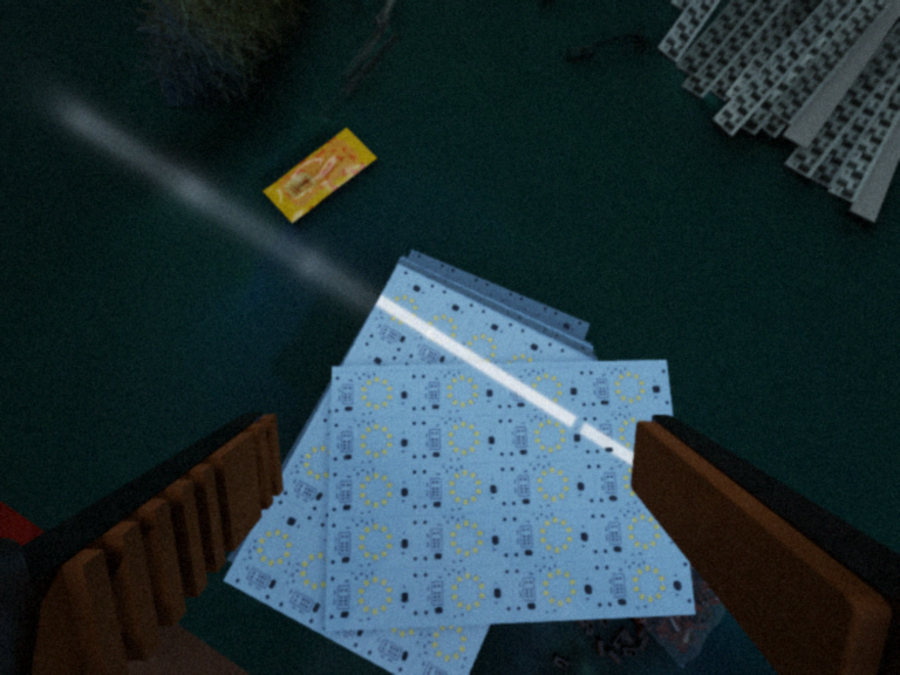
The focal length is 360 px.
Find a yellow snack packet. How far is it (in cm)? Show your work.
Position in the image: (328, 170)
Endpoints: (277, 207), (362, 142)
Size in pixels = √((362 - 277)² + (207 - 142)²) = 107 px
Physical size ≈ 11.2 cm
Distance = focal length × physical size / size in pixels = 360 × 11.2 / 107 = 37.7 cm
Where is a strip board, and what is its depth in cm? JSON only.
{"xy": [859, 29], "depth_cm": 42.8}
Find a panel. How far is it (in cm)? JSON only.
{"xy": [284, 560], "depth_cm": 23.4}
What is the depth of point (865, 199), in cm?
40.1
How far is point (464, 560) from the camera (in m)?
0.235
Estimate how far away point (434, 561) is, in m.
0.234
